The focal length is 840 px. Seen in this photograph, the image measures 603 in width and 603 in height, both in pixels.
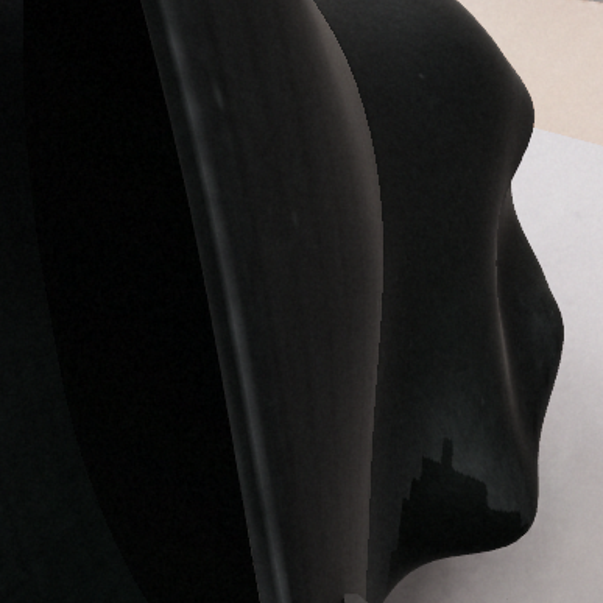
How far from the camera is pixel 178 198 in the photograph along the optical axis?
302 mm

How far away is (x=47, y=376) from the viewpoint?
0.950ft

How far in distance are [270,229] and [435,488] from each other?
0.313ft

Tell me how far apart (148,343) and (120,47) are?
0.10 m

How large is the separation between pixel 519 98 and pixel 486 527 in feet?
0.30

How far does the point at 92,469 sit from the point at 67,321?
53mm

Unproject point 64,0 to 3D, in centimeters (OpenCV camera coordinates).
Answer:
(-6.6, -8.5, 25.0)

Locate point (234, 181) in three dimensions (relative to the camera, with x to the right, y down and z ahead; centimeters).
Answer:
(-0.5, -0.9, 6.1)

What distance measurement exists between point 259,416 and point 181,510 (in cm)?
21.0

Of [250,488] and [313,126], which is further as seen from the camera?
[313,126]

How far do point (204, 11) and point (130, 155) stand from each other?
0.23m

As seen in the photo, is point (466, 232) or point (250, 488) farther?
point (466, 232)

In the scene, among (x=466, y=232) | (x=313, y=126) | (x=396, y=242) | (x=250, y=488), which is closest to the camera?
(x=250, y=488)

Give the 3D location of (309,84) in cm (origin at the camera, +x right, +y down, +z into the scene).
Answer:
(0.1, -2.1, 8.2)

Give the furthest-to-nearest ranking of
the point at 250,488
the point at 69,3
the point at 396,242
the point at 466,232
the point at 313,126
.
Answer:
the point at 69,3 > the point at 466,232 > the point at 396,242 > the point at 313,126 > the point at 250,488

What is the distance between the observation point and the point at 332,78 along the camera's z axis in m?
0.09

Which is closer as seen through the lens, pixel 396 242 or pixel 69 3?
pixel 396 242

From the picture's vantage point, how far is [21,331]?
29.5 cm

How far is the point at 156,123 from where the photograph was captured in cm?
28.6

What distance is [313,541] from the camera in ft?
0.22

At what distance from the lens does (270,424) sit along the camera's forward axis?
0.199ft

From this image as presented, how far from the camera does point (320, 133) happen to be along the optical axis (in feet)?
0.27

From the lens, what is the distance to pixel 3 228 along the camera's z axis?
295 millimetres
